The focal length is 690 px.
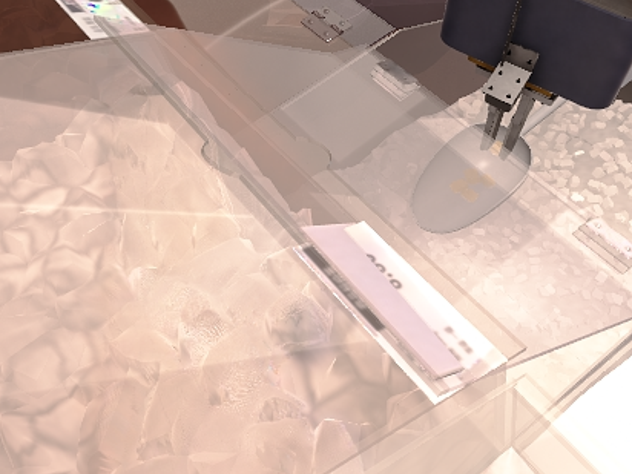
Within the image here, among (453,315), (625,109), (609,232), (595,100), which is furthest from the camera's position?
(625,109)

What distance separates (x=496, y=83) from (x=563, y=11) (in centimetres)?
7.5

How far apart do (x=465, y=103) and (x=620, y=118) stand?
15.9 centimetres

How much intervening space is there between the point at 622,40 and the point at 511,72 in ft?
0.292

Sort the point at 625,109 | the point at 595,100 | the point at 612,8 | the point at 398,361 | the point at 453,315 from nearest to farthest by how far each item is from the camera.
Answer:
the point at 398,361 → the point at 453,315 → the point at 612,8 → the point at 595,100 → the point at 625,109

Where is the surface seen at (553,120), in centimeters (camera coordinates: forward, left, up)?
(72.2, -25.4, 12.4)

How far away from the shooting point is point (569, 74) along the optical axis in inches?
20.94

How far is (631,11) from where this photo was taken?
1.600 feet

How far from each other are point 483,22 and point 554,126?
0.208m

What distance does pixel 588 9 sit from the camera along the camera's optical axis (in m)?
0.491

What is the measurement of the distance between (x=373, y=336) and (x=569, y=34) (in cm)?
33.4

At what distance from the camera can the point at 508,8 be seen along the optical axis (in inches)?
20.80

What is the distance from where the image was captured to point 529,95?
570 mm

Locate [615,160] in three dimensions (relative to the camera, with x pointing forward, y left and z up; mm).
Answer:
(667, -297, 76)

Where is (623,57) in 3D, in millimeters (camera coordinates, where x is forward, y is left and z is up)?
(502, -230, 134)

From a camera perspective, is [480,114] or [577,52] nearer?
[577,52]

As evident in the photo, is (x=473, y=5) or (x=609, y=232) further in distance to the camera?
(x=473, y=5)

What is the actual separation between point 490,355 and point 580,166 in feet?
1.472

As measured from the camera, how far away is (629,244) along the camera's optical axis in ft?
1.460

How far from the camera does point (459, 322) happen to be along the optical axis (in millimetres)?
310

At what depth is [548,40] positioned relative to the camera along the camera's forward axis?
0.525 metres

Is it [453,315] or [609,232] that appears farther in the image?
[609,232]

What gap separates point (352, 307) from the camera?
0.309 metres
